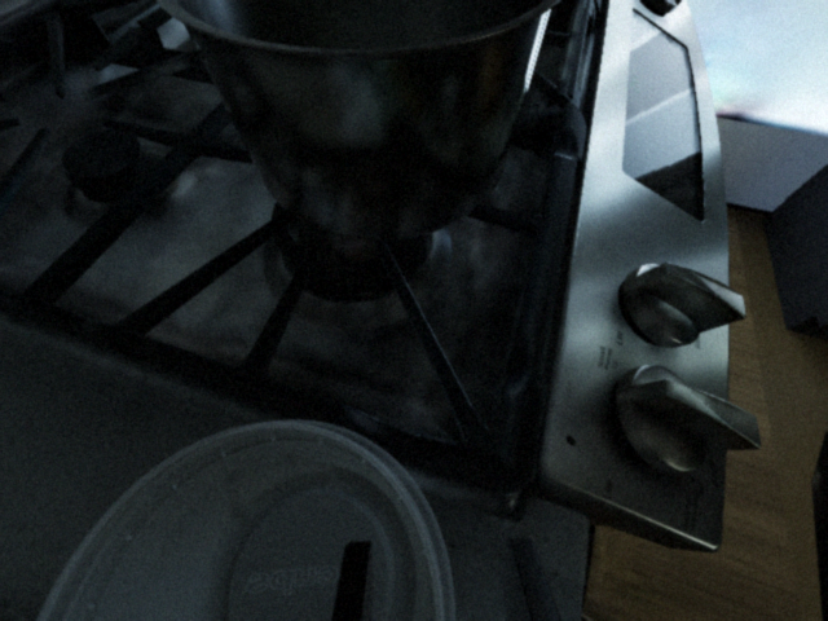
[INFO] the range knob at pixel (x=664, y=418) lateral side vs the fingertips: right
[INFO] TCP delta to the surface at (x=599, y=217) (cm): right: 11.7 / up: 7.6 / forward: 17.6
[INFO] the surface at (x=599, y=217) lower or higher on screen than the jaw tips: higher
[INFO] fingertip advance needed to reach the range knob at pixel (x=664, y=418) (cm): 7.3
